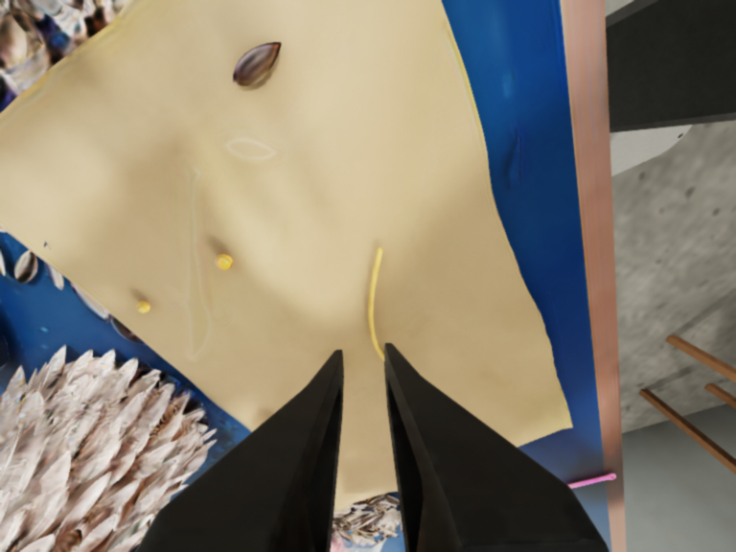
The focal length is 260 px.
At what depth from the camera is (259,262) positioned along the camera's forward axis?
12.6 cm

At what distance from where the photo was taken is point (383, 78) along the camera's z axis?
0.097 m

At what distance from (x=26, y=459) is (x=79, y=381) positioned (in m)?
0.034

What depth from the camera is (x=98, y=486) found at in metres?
0.113

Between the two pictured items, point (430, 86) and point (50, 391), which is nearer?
point (430, 86)

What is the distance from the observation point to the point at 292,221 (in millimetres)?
118

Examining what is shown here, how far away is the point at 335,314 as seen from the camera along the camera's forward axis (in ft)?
0.459

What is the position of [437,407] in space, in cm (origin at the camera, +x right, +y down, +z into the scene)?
(1.6, 3.0, 5.9)

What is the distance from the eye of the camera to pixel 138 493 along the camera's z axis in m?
0.127

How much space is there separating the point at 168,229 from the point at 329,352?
100mm

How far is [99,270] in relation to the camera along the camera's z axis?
0.124 m

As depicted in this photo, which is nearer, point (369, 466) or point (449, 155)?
point (449, 155)

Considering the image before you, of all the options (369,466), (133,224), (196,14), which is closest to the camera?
(196,14)

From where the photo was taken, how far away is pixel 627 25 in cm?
25.6

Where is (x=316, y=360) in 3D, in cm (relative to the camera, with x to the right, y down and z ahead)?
(-3.0, 5.0, 15.3)

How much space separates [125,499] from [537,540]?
6.94 inches

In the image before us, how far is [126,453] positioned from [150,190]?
128mm
